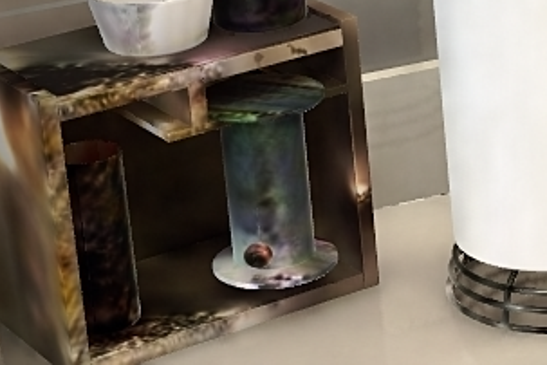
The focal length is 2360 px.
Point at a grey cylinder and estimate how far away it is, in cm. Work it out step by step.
Position in the image: (273, 232)
Edge pixels: (267, 74), (276, 288)
Apparent span = sqrt((276 - 267)**2 + (288 - 74)**2) = 214 px
Actual span ~ 14.7 cm
Distance = focal length * actual span / apparent span = 2360 * 14.7 / 214 = 162.1 cm
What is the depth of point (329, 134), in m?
1.647
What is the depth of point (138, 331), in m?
1.591
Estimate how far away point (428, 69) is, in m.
1.779
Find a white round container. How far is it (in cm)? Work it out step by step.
Position in the image: (148, 8)
Edge pixels: (94, 17), (210, 6)
Apparent span = sqrt((210 - 94)**2 + (17 - 6)**2) = 117 px
Actual span ~ 7.8 cm
Distance = focal length * actual span / apparent span = 2360 * 7.8 / 117 = 157.3 cm
